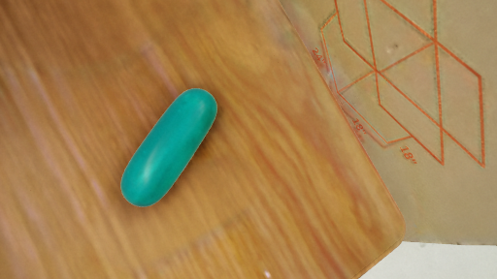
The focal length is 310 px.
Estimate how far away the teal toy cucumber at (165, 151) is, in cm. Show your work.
Physical size ≈ 6.9 cm
Edges: (129, 202), (208, 92)
Size in pixels = √((208 − 129)² + (202 − 92)²) = 135 px
Depth = focal length × physical size / size in pixels = 310 × 6.9 / 135 = 15.8 cm
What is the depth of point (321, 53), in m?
0.25
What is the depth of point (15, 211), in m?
0.15
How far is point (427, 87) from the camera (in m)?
0.19
